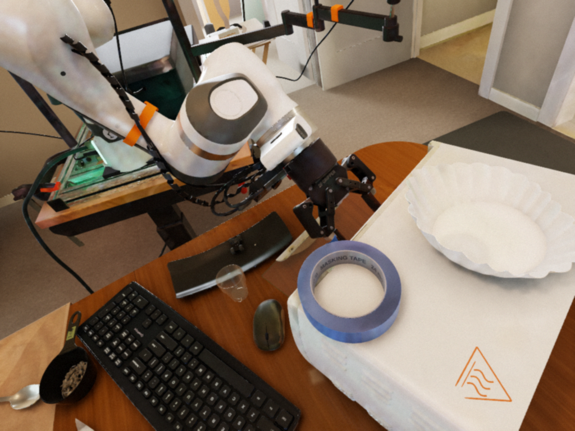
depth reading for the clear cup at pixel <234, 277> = 62.7 cm.
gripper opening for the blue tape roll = 10.7 cm.
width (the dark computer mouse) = 5.3 cm.
